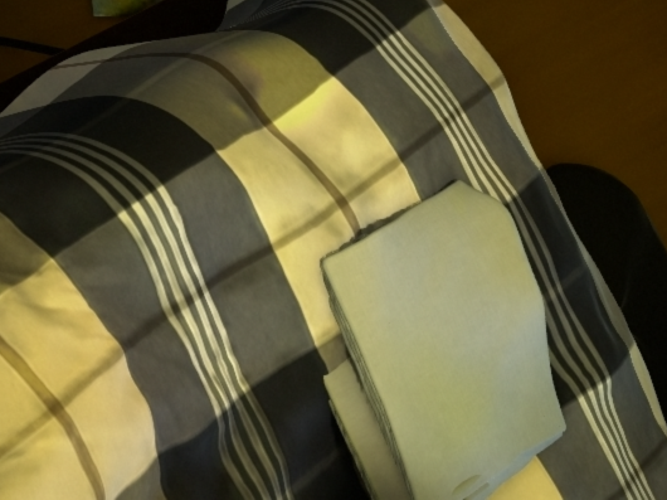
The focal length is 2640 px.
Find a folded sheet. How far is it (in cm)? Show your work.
Position in the image: (472, 409)
Edges: (401, 214), (510, 478)
Size in the image = sqrt((510 - 401)^2 + (478 - 214)^2) = 286 px
True size ≈ 20.3 cm
Depth = focal length * true size / size in the image = 2640 * 20.3 / 286 = 187.4 cm
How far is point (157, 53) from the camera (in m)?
1.85
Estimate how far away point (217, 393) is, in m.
1.71
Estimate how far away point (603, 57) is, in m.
3.07
